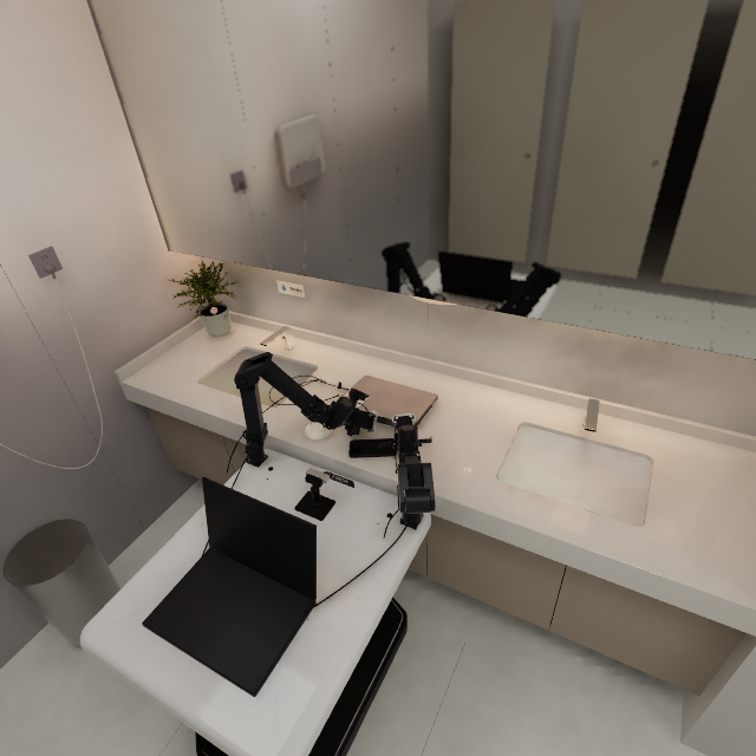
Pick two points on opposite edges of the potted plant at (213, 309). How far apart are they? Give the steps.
Actual size ≈ 32.3 cm
Edges: (194, 271), (226, 334)
Apparent size = √((226 - 194)² + (334 - 271)²) = 71 px
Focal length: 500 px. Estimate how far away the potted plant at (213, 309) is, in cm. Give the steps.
Distance = focal length · actual size / apparent size = 500 · 32.3 / 71 = 227.5 cm
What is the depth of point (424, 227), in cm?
158.1
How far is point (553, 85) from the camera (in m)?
1.21
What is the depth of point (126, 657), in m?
1.27
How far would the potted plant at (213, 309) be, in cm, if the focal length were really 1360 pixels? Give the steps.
Distance = focal length · actual size / apparent size = 1360 · 32.3 / 71 = 618.7 cm
